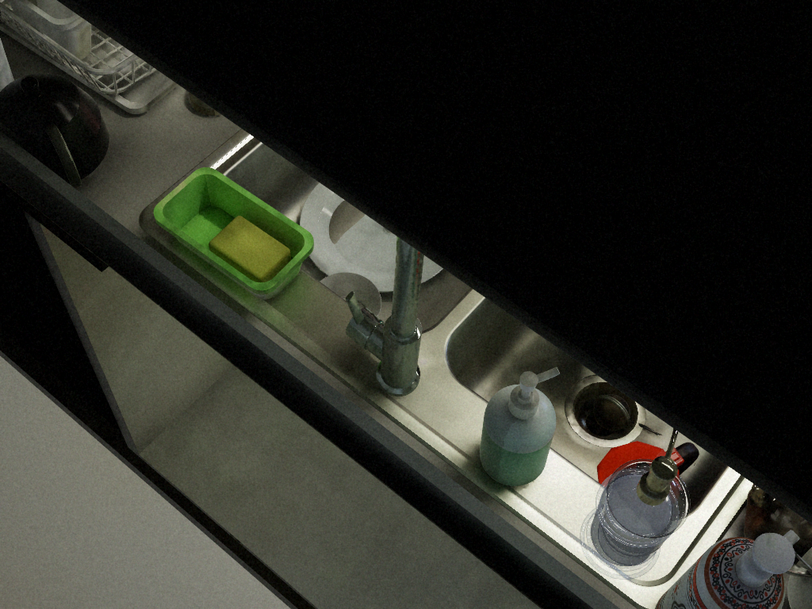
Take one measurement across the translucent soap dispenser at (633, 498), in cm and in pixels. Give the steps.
True size ≈ 8.9 cm
Edges: (606, 479), (677, 529)
Size in the image = √((677 − 606)² + (529 − 479)²) = 87 px
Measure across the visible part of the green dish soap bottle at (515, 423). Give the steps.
True size ≈ 7.8 cm
Edges: (483, 420), (555, 428)
Size in the image = √((555 − 483)² + (428 − 420)²) = 72 px
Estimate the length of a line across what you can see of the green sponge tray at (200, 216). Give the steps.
True size ≈ 19.7 cm
Edges: (175, 188), (297, 274)
Size in the image = √((297 − 175)² + (274 − 188)²) = 149 px
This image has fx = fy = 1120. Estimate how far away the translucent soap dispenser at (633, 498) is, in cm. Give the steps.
Distance = focal length × true size ÷ size in the image = 1120 × 8.9 ÷ 87 = 114.6 cm
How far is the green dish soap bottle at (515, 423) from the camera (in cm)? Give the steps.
Distance = focal length × true size ÷ size in the image = 1120 × 7.8 ÷ 72 = 121.3 cm
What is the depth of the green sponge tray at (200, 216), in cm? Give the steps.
Distance = focal length × true size ÷ size in the image = 1120 × 19.7 ÷ 149 = 148.1 cm
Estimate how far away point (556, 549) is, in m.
1.262
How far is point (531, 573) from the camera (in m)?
1.174
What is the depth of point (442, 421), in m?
1.343
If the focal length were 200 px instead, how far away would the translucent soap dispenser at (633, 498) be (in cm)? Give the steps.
Distance = focal length × true size ÷ size in the image = 200 × 8.9 ÷ 87 = 20.5 cm
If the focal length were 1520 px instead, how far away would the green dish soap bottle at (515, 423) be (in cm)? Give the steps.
Distance = focal length × true size ÷ size in the image = 1520 × 7.8 ÷ 72 = 164.7 cm
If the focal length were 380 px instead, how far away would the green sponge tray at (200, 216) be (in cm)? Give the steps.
Distance = focal length × true size ÷ size in the image = 380 × 19.7 ÷ 149 = 50.2 cm
